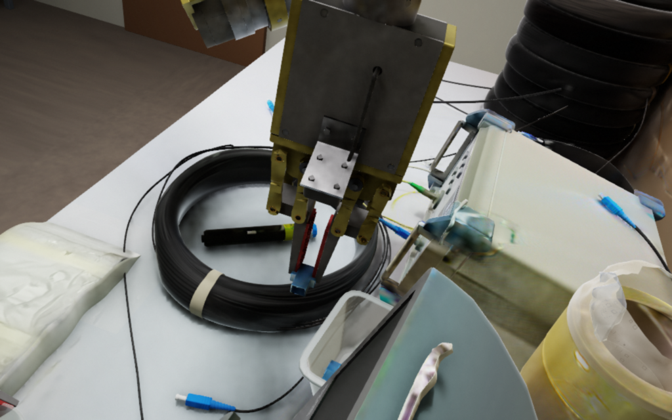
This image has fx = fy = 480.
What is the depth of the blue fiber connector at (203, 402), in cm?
45.2
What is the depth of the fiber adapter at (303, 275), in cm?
40.5
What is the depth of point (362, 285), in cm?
60.1
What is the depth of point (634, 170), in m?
0.971
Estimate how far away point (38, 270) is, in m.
0.507
